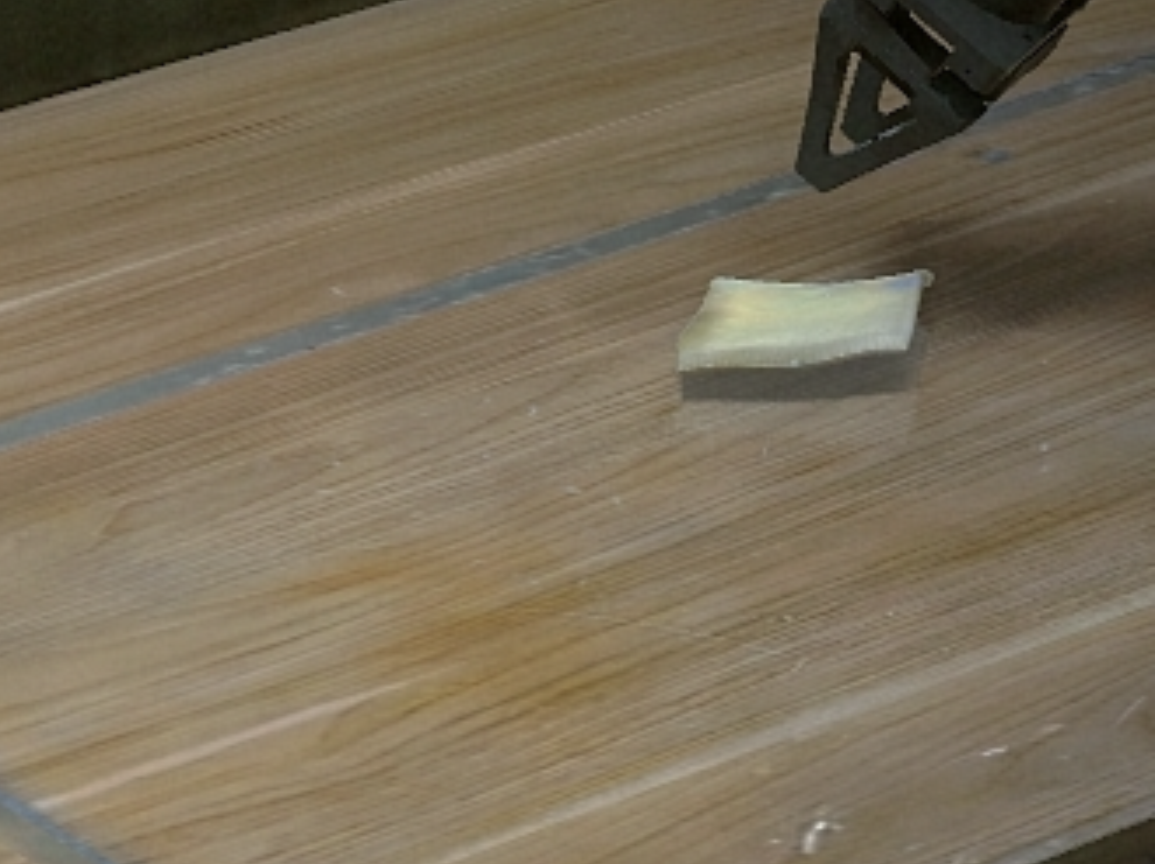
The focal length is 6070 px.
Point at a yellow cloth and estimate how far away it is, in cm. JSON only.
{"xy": [866, 327], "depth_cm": 217.6}
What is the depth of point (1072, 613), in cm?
200.8
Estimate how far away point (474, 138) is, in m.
2.420
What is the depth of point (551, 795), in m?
1.905
